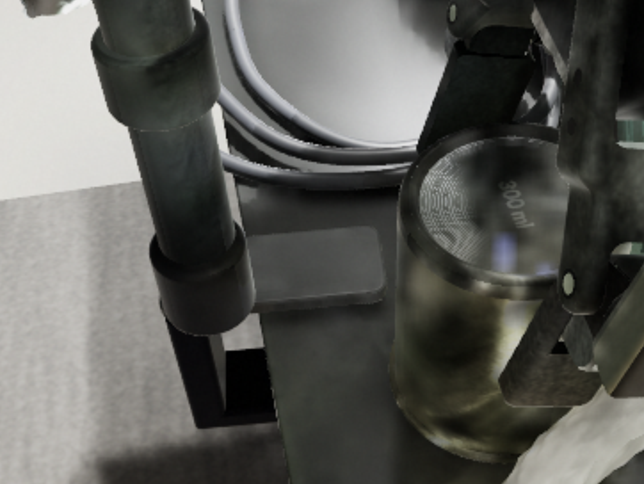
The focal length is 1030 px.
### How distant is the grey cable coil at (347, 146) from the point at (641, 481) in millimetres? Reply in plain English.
From the point at (641, 481) to the grey cable coil at (347, 146) it is 150 millimeters.

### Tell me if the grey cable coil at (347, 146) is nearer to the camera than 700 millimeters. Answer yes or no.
yes

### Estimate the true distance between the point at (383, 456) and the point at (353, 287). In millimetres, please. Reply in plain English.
The direct distance between the point at (383, 456) and the point at (353, 287) works out to 57 millimeters.

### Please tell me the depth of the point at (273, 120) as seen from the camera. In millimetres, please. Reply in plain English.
The distance between the lens and the point at (273, 120) is 378 millimeters.

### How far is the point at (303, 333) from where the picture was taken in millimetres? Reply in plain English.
The distance from the camera to the point at (303, 333) is 310 millimeters.

